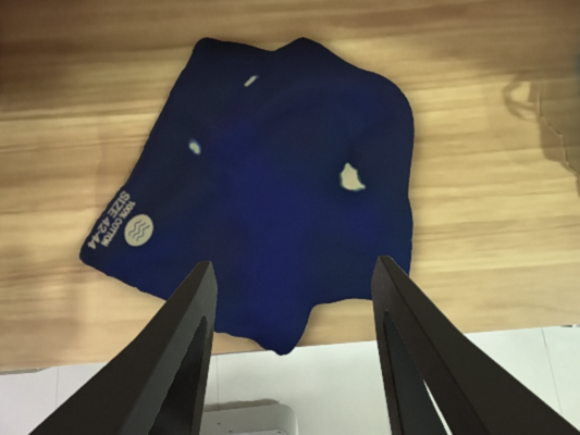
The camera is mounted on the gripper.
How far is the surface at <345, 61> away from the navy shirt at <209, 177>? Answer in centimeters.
18.4 centimeters or so.
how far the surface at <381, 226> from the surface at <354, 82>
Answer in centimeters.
I'd say 14.8 centimeters.
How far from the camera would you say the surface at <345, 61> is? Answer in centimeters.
Its depth is about 34.8 centimeters.
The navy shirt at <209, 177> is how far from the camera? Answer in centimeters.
I'd say 31.8 centimeters.
